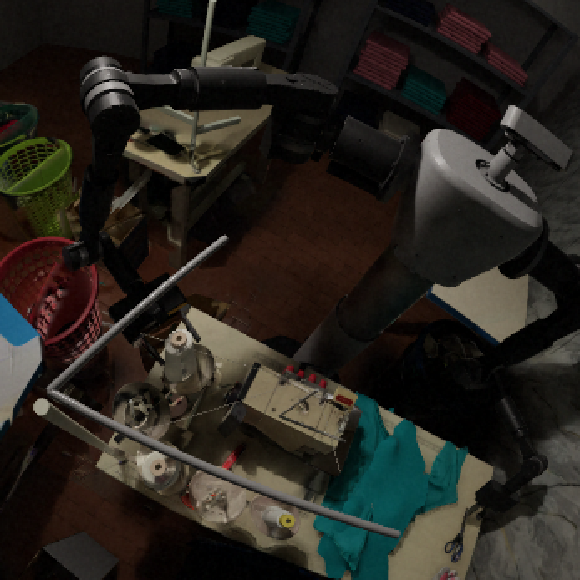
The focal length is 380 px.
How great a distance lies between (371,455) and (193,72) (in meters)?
1.07

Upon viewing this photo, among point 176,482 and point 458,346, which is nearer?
point 176,482

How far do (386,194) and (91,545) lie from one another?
1.68 meters

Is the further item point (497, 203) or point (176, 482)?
point (176, 482)

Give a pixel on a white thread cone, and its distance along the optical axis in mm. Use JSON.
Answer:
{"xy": [181, 370], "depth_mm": 720}

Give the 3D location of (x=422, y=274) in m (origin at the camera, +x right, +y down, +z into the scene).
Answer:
(0.307, -0.040, 0.858)

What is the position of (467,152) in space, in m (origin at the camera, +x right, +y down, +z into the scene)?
(0.369, -0.293, 0.711)

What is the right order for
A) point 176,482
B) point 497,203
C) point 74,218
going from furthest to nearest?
point 74,218 > point 176,482 > point 497,203

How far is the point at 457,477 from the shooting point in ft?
3.58

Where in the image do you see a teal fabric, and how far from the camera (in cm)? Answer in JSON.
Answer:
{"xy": [391, 493], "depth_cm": 99.2}

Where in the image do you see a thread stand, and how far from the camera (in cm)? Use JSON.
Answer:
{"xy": [211, 480], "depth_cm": 72.5}

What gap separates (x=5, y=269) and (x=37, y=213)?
609 millimetres

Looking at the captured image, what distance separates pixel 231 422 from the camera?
844 millimetres

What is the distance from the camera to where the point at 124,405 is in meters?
0.71

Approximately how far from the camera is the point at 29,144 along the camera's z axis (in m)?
1.62

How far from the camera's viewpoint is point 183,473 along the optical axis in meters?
0.71

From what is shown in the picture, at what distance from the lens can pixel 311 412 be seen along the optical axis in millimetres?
856

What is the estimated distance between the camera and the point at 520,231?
2.172 feet

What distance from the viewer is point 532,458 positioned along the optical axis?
2.764 ft

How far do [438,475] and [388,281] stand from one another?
66.0 cm
